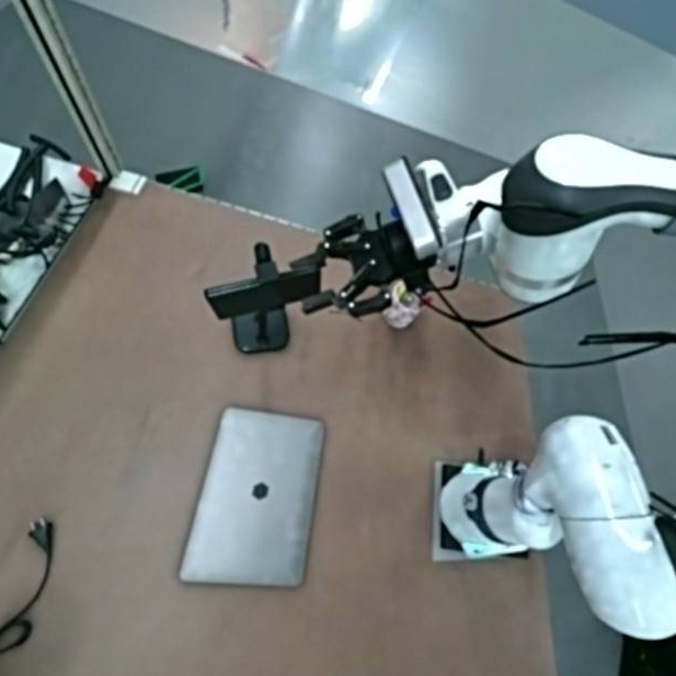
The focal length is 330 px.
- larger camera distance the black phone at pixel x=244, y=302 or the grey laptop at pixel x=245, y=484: grey laptop
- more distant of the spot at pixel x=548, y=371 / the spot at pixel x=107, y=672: spot at pixel x=548, y=371
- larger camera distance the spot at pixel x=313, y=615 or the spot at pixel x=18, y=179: spot at pixel x=18, y=179
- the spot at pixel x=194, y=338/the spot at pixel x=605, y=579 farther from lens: spot at pixel x=194, y=338
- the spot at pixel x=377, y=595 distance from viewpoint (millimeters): 614
